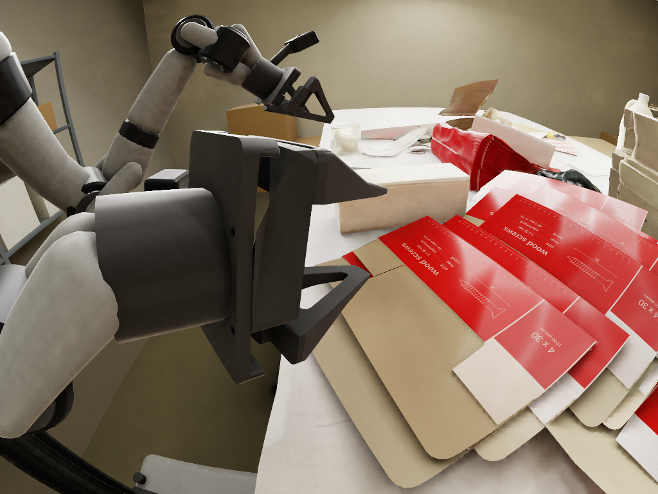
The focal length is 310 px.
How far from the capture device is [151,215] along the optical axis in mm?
91

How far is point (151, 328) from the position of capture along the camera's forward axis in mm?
93

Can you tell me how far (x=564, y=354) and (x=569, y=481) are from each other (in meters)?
0.118

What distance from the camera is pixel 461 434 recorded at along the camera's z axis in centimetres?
19.2

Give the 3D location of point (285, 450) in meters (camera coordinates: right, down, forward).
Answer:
(-0.036, 0.171, 0.219)

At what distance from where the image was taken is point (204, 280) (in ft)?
0.322

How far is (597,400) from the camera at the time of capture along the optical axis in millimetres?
179

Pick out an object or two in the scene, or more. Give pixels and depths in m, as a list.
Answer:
- crumpled white paper (385,148): 0.927 m
- flat carton (448,377): 0.240 m
- translucent plastic cup (345,128): 0.864 m

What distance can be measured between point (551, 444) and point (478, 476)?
0.077m

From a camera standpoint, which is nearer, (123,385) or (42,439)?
(42,439)

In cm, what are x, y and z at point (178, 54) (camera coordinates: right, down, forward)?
(-20.7, -26.5, 33.3)

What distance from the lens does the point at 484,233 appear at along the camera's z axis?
395 millimetres

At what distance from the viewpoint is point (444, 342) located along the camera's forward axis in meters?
0.274

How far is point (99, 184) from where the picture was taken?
0.338 meters

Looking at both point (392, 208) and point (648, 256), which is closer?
point (648, 256)

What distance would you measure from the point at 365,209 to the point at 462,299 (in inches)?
8.94

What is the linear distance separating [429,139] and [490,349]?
870 mm
